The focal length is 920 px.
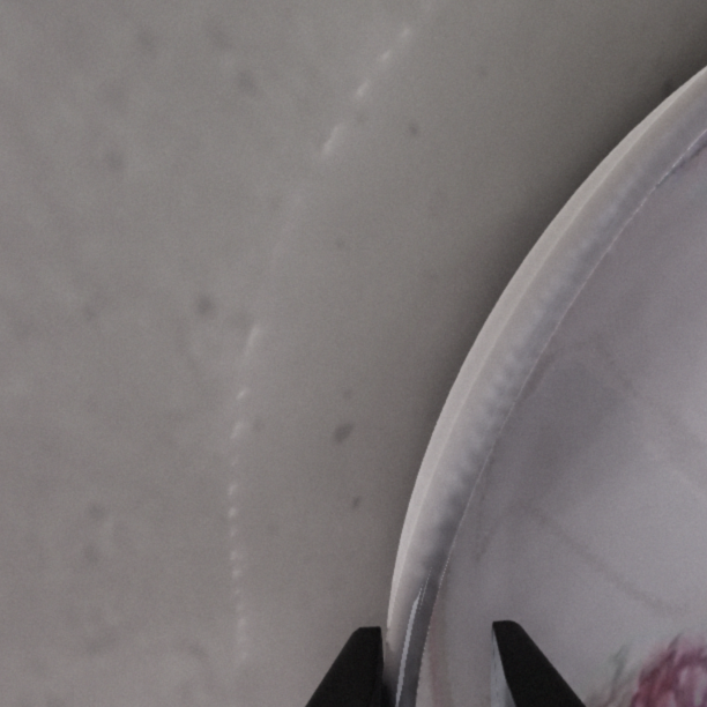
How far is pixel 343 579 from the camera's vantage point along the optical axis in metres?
0.12

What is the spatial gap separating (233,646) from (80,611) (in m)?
0.02

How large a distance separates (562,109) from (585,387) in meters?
0.04

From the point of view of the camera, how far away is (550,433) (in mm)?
122

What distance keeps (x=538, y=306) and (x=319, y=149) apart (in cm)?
2.9

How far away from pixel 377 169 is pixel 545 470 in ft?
0.16

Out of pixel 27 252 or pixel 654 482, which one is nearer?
pixel 27 252

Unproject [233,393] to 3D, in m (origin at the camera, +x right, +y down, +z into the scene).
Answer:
(-0.013, 0.004, 0.101)

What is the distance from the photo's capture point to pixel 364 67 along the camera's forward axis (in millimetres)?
95

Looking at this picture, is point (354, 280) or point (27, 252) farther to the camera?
point (354, 280)

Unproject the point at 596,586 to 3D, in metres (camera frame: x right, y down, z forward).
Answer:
(0.039, 0.038, 0.144)

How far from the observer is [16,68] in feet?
0.26

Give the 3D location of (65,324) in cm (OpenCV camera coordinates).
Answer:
(-2.7, -0.3, 8.8)

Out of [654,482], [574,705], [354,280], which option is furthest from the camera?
[654,482]

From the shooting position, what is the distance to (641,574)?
0.15 metres

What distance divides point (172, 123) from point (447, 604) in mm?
70

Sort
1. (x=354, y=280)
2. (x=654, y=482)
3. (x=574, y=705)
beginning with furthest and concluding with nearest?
(x=654, y=482)
(x=354, y=280)
(x=574, y=705)

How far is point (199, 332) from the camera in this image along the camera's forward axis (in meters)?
0.10

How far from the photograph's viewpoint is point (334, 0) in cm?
9.0

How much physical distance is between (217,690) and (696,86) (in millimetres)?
90

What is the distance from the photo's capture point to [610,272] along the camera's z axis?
115mm

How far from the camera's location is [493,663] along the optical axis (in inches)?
4.18

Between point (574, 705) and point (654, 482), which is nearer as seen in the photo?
point (574, 705)
